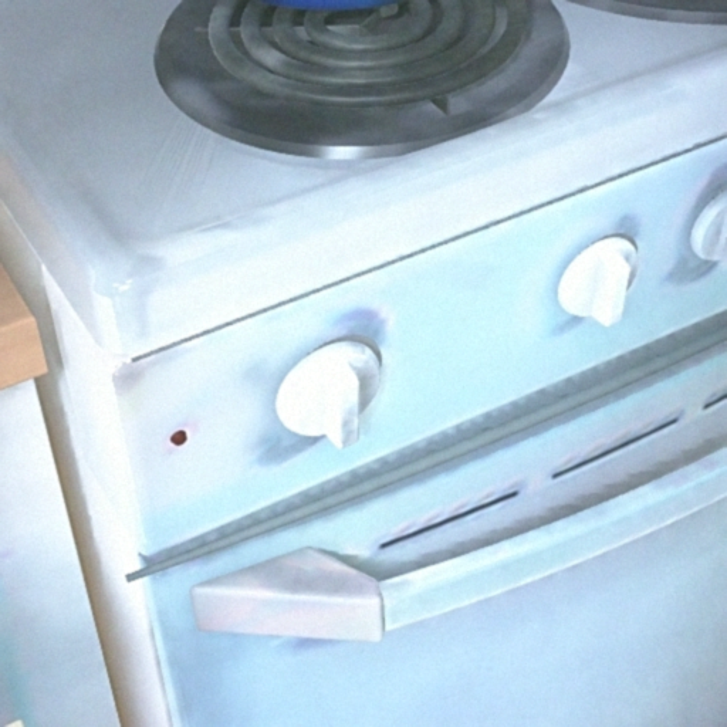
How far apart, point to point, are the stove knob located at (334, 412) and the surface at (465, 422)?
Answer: ~116 mm.
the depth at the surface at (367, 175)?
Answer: ~553 mm.
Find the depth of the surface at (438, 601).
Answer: ~636 mm.
